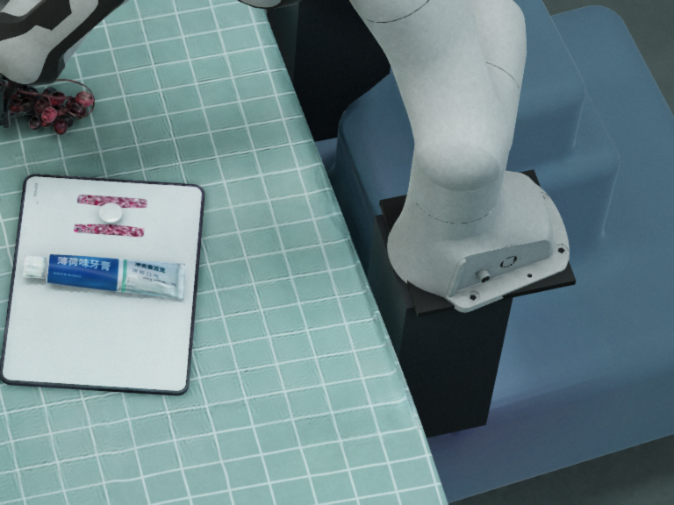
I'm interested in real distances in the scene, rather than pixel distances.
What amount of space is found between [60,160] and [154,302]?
0.797ft

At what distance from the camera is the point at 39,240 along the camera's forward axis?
129.79 inches

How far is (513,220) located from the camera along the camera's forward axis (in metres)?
3.24

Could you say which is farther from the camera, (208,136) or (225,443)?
(208,136)

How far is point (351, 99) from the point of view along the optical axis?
377.7 centimetres

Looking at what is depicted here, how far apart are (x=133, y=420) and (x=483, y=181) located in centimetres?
52.3

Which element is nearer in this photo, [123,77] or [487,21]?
[487,21]

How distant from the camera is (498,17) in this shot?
3.04 meters

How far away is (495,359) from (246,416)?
41.6 centimetres

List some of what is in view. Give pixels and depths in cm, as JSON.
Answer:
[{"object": "pink patterned card", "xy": [97, 229], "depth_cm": 331.0}]

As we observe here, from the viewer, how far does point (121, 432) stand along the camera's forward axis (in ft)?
10.39

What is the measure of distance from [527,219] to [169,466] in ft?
1.73

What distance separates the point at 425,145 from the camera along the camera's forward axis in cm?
297.4

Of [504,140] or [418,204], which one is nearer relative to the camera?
[504,140]

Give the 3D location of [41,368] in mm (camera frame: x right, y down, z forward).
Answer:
(-351, 138, 3199)

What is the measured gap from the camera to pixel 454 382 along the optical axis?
3.48 metres

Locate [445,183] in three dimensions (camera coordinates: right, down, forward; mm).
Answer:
(120, -76, 2990)

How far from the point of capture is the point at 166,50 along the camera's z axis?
3.47 metres
